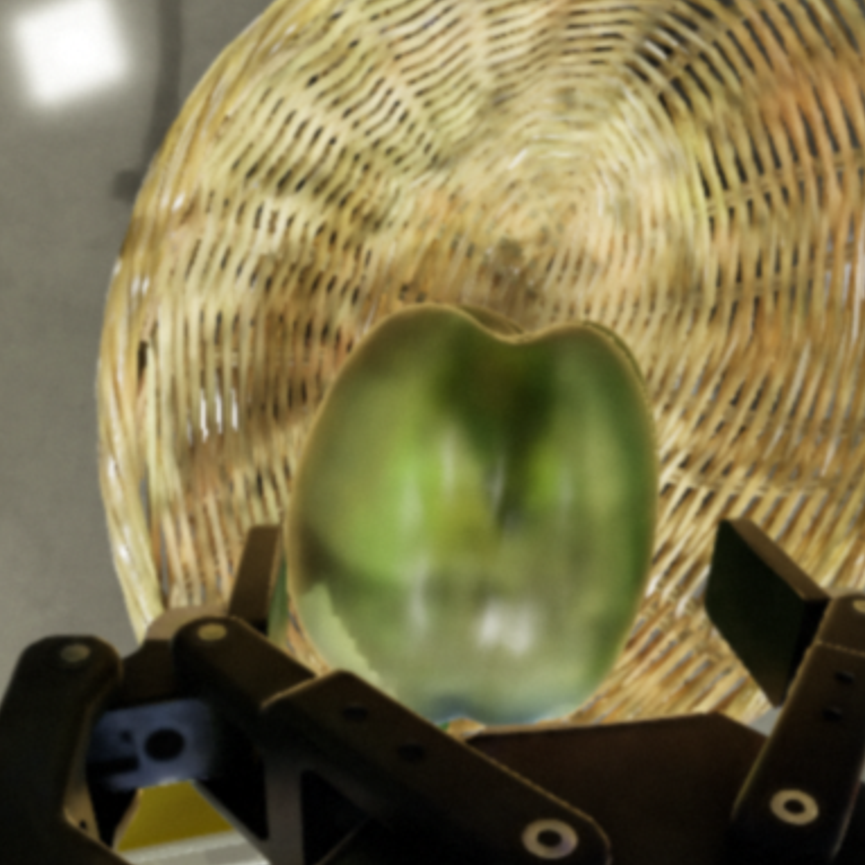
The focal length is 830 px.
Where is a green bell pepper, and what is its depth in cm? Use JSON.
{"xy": [493, 561], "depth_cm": 14.3}
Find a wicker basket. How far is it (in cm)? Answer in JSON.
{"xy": [464, 211], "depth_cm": 19.4}
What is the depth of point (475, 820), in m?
0.070
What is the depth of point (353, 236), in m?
0.185
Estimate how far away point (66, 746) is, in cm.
8.4
